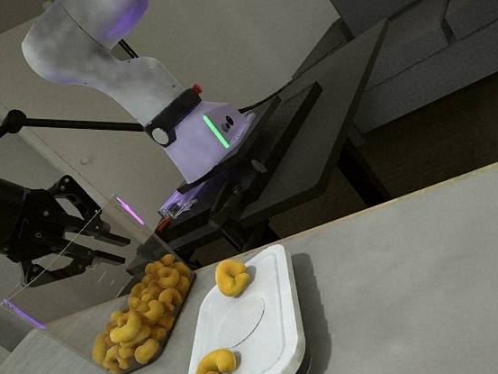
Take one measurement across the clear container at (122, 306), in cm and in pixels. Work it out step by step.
Physical size ≈ 15.0 cm
Edge pixels: (60, 253), (163, 351)
Apparent size = √((163 - 60)² + (351 - 253)²) = 142 px
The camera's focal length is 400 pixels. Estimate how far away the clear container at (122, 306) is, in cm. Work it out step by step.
Distance = focal length × physical size / apparent size = 400 × 15.0 / 142 = 42.3 cm
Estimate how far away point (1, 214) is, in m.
0.388
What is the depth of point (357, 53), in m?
1.001
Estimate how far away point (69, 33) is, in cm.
67.7
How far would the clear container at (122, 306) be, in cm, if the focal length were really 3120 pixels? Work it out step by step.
Distance = focal length × physical size / apparent size = 3120 × 15.0 / 142 = 329.6 cm
